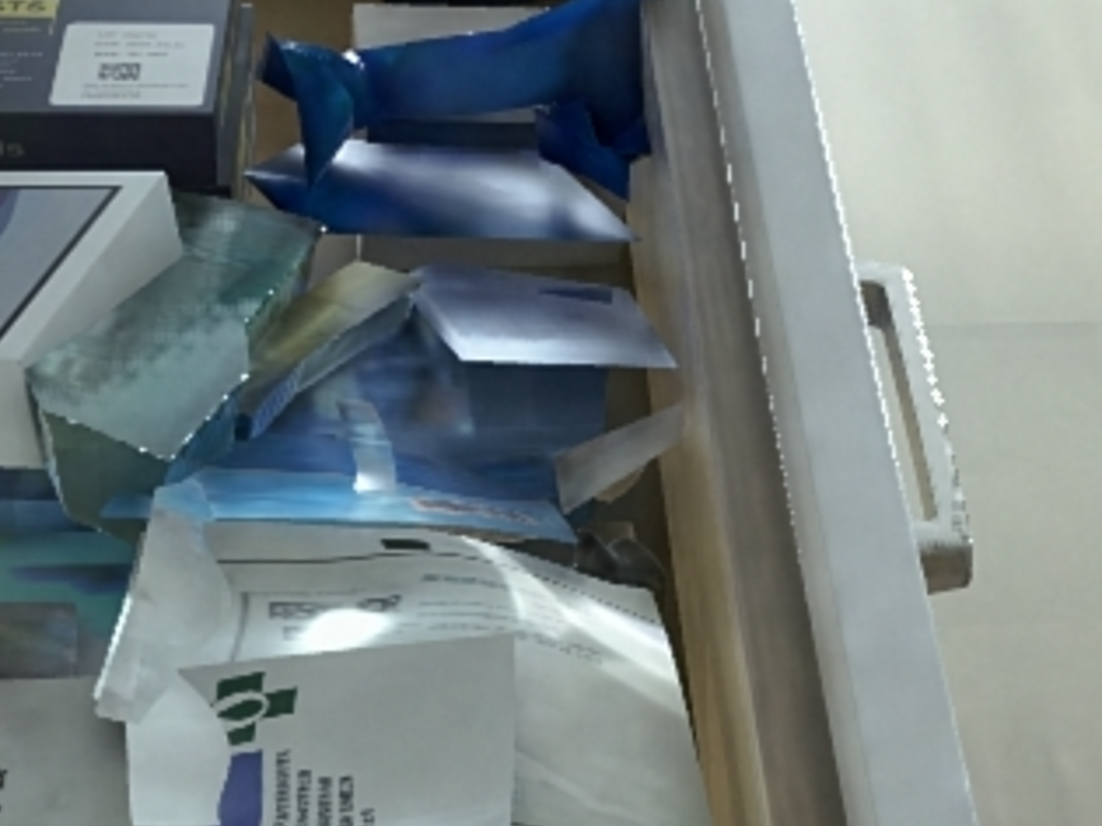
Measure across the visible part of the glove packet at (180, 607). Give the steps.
Real size ≈ 2.0 cm
Opposite edges: (133, 594), (223, 619)
Size in pixels = √((223 - 133)² + (619 - 594)²) = 93 px
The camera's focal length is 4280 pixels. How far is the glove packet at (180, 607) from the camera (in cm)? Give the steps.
Distance from the camera = focal length × real size / size in pixels = 4280 × 2.0 / 93 = 92.0 cm
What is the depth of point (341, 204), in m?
1.139
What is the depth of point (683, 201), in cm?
105.5
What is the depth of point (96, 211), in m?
1.043
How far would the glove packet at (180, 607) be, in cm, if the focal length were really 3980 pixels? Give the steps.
Distance from the camera = focal length × real size / size in pixels = 3980 × 2.0 / 93 = 85.6 cm
